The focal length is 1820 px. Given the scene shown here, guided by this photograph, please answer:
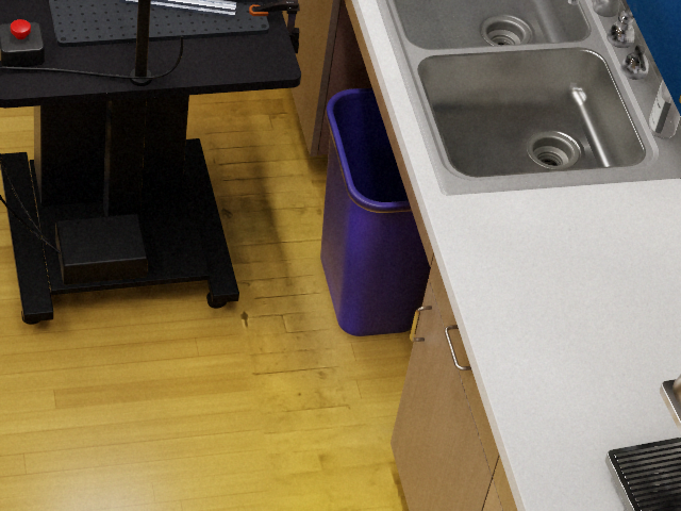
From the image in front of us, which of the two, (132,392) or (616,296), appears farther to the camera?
(132,392)

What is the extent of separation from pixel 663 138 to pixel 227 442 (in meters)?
1.22

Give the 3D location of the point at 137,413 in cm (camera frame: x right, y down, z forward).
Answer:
(-46.9, 36.5, 419.9)

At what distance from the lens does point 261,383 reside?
4.30 metres

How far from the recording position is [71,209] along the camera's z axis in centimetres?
446.0

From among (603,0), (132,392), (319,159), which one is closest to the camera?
(603,0)

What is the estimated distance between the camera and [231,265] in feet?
14.51

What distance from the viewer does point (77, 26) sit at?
12.641 feet

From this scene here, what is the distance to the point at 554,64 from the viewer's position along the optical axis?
3939mm

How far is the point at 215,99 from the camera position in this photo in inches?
194.23

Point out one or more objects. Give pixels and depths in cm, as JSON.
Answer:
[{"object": "cabinet door", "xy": [430, 415], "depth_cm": 376.0}]

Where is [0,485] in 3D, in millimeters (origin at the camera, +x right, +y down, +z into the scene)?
(-753, 510, 4023)

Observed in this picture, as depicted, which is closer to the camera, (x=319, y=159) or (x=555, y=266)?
(x=555, y=266)

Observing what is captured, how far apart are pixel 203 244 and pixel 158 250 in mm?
123

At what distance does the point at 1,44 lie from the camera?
3739 mm

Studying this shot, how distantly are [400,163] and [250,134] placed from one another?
3.602 ft

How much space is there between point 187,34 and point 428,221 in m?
0.72

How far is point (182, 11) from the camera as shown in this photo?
392.5cm
